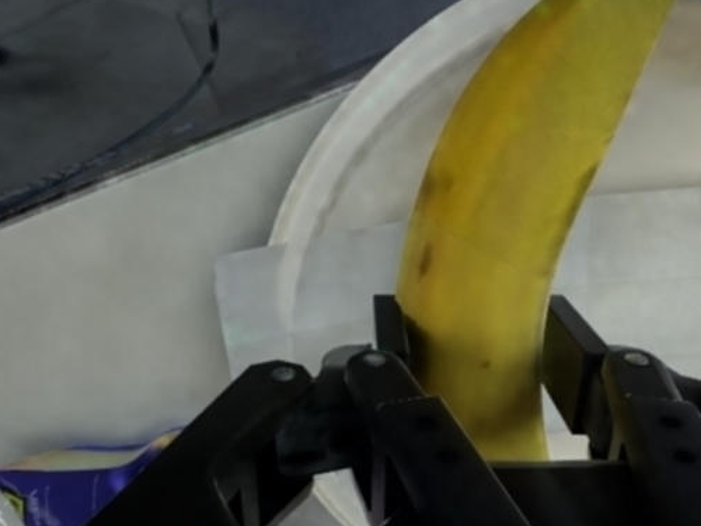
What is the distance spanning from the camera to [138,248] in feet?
0.675

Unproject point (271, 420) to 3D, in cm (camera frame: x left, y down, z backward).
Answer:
(1.4, 2.8, -10.8)

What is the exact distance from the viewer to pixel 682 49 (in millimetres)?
176

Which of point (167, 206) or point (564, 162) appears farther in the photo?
point (167, 206)

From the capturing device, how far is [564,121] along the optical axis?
0.127m

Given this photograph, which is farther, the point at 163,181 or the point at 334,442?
the point at 163,181

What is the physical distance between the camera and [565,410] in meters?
0.143

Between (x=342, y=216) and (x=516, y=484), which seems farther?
(x=342, y=216)

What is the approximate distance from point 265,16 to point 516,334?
3.132 ft

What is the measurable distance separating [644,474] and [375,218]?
4.77 inches

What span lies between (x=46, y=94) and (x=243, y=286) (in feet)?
3.336

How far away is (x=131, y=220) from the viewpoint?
7.98 inches

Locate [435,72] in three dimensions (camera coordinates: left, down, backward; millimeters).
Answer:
(-23, -51, -165)

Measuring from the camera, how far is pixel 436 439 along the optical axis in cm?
9.2

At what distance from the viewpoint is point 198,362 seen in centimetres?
21.9

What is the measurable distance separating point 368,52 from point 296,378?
95.7cm

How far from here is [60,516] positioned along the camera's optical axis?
0.674ft

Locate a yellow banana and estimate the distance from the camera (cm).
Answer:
[508, 218], 13.4 cm
